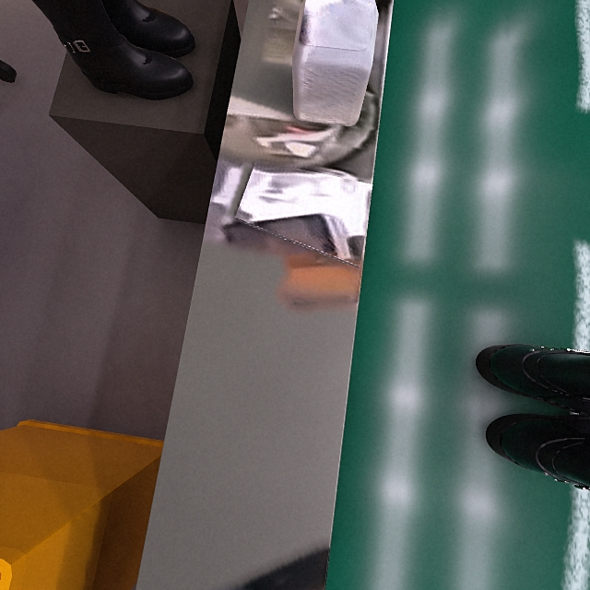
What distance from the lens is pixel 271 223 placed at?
21.31 inches

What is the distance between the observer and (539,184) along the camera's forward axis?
0.58 metres

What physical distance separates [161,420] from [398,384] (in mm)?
998

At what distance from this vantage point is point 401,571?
0.49 meters

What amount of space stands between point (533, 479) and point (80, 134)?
1120 mm

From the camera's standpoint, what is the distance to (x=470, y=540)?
494 mm

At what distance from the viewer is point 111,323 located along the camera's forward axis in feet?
4.26

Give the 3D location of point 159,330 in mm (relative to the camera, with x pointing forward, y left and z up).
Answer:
(1292, 499, -131)

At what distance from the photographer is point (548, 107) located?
1.968 ft

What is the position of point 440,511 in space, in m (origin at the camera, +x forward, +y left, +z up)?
(0.500, -0.208, -0.309)

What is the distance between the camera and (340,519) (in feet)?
1.64

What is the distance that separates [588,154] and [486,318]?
336 mm

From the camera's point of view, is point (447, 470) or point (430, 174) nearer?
point (447, 470)

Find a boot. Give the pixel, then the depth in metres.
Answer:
[501,370], 0.464 metres

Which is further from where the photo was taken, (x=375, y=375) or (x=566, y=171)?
(x=566, y=171)

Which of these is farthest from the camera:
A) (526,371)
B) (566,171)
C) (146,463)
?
(146,463)

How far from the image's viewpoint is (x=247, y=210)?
545 mm

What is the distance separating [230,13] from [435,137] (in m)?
0.59

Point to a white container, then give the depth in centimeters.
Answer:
(323, 63), 45.8 centimeters
